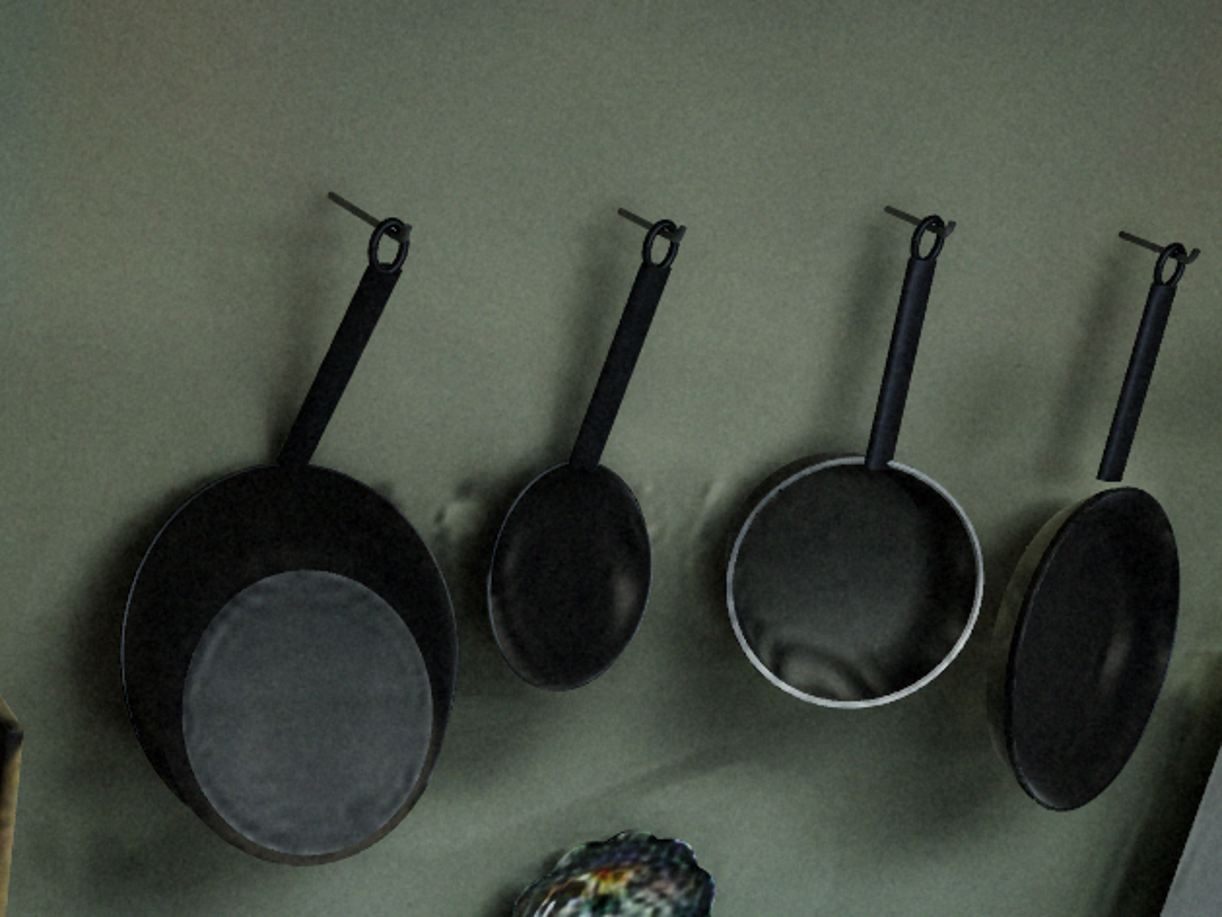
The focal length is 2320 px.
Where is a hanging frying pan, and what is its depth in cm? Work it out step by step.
Pixel: (1081, 677)
Opposite edges: (1041, 806), (1121, 488)
Apparent size = √((1121 - 1041)² + (806 - 488)²) = 328 px
Actual size ≈ 27.4 cm
Distance from the camera = focal length · actual size / apparent size = 2320 · 27.4 / 328 = 193.8 cm
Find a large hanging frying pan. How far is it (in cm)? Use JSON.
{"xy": [321, 626], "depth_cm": 166.3}
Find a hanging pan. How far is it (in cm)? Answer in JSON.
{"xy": [842, 574], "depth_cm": 189.6}
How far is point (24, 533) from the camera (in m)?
1.64
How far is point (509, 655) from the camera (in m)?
1.76
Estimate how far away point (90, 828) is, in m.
1.77
